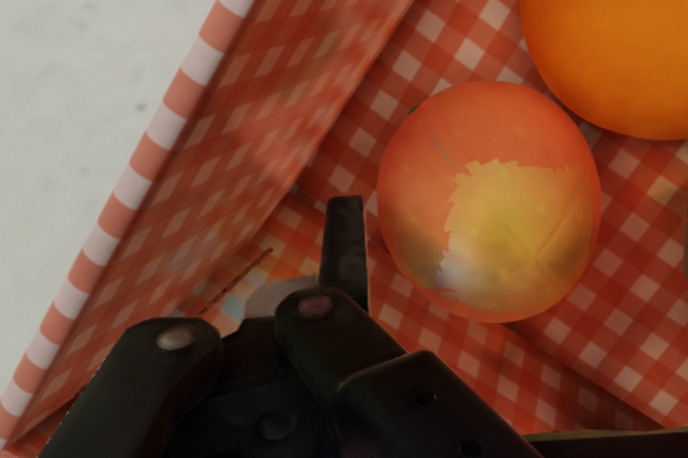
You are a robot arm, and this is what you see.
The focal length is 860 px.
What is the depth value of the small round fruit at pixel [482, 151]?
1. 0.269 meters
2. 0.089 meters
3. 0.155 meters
3.
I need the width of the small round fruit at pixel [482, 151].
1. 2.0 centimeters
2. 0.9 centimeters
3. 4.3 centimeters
3.
